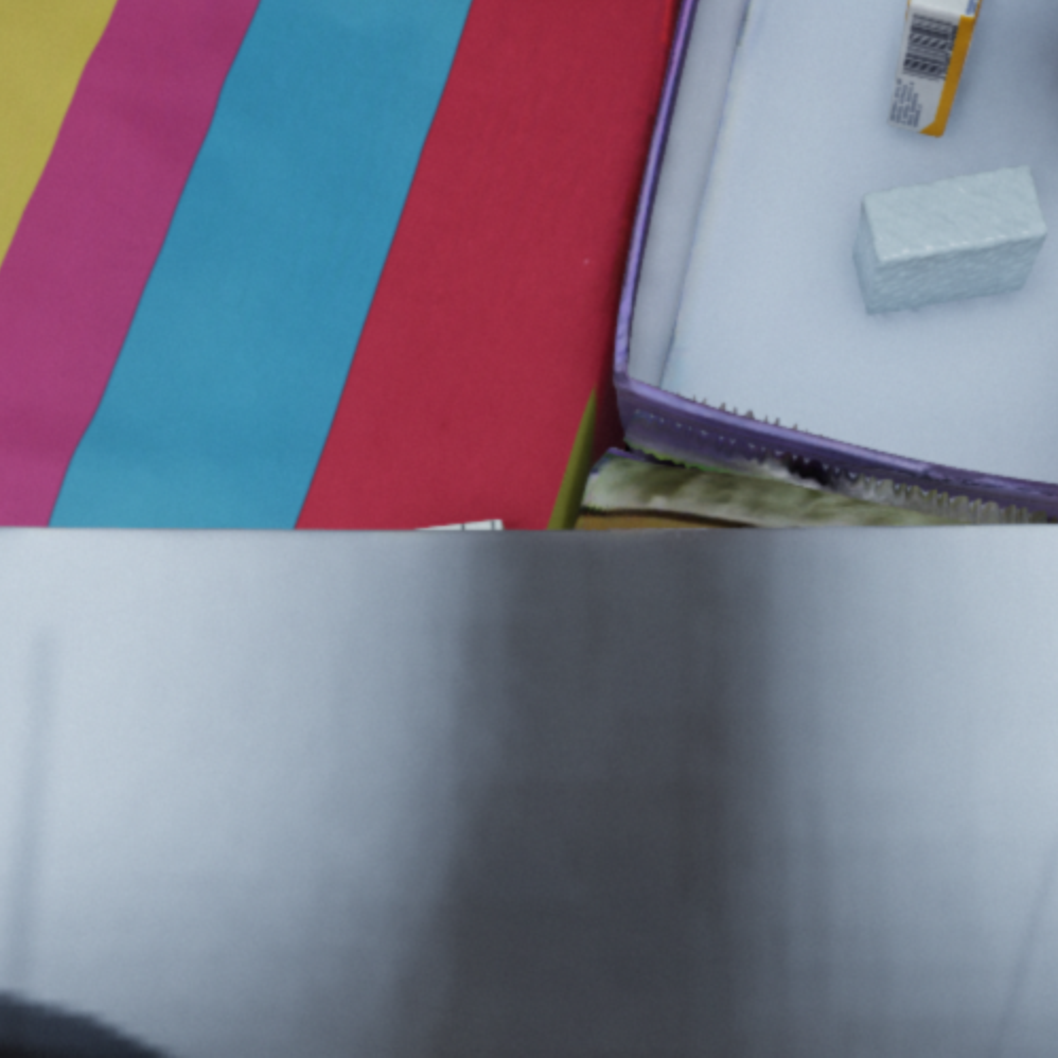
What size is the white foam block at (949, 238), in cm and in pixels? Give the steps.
Actual span ≈ 7.0 cm
Endpoints: (852, 256), (1047, 222)
Span in the image = sqrt((1047 - 852)^2 + (256 - 222)^2) = 198 px
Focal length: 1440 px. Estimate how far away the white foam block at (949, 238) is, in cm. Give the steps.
Distance from the camera = focal length * actual span / span in the image = 1440 * 7.0 / 198 = 50.9 cm
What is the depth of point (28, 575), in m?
0.066
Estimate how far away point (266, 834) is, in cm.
6.1
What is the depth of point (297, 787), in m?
0.062
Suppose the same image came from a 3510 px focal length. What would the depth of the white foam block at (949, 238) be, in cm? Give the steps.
Distance from the camera = focal length * actual span / span in the image = 3510 * 7.0 / 198 = 124.1 cm
